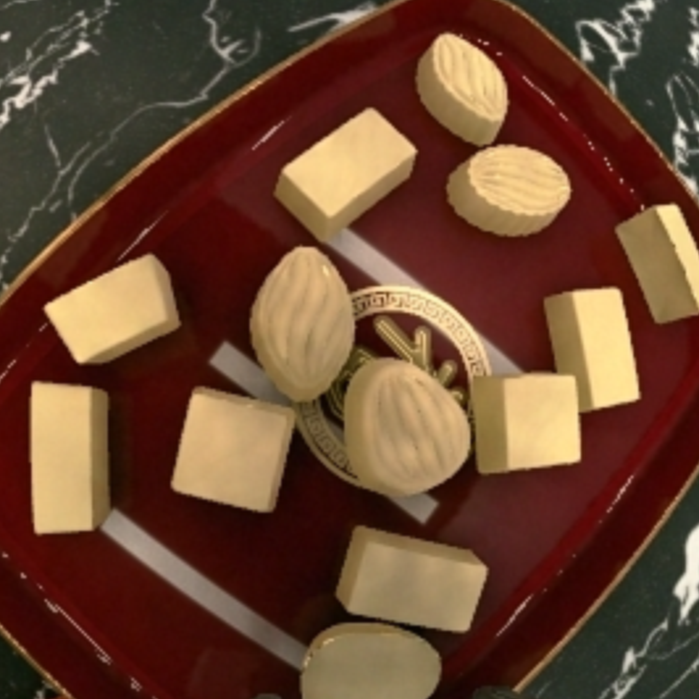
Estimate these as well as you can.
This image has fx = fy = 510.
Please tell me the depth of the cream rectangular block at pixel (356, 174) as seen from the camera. 119 mm
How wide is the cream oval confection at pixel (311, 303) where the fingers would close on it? 26 mm
